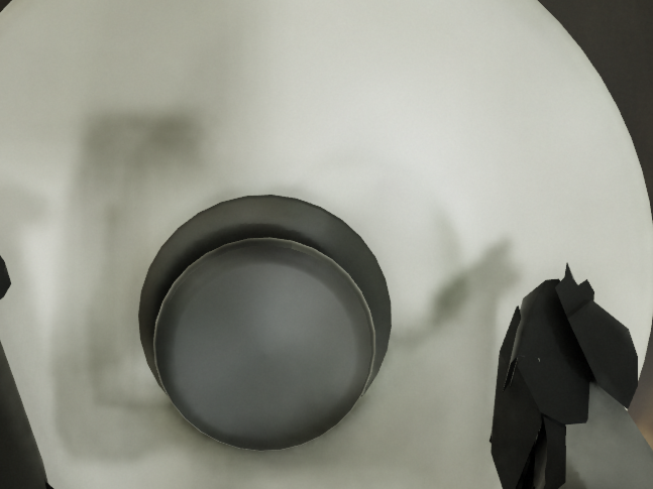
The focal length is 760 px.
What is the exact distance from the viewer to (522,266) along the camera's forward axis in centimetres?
14.6

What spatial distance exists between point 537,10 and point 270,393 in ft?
0.272

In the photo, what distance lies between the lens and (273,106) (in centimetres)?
13.7

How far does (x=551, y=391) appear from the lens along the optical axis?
0.104 m

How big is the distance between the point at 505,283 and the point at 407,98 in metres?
0.040

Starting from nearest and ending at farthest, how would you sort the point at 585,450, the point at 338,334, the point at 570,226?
the point at 585,450 → the point at 338,334 → the point at 570,226

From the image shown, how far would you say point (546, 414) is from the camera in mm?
101

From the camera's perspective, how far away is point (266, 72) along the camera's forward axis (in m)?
0.136

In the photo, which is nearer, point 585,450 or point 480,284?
point 585,450

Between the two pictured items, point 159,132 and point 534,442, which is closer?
point 534,442

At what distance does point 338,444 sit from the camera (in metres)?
0.149

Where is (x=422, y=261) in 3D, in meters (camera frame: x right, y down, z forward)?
(0.018, 0.003, 0.144)

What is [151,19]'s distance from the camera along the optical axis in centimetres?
13.3

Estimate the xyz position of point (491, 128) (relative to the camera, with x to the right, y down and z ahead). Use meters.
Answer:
(0.030, -0.021, 0.141)

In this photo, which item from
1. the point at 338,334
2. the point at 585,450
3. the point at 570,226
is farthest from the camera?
the point at 570,226

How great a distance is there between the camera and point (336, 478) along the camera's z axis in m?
0.150

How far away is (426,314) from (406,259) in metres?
0.011

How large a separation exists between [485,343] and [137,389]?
0.068 meters

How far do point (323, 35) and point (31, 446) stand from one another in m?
0.085

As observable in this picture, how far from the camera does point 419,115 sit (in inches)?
5.49

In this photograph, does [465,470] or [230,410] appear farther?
[465,470]

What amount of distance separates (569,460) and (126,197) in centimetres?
8.7

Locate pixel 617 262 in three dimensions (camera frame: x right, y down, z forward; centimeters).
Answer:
(5.5, 0.3, 14.7)
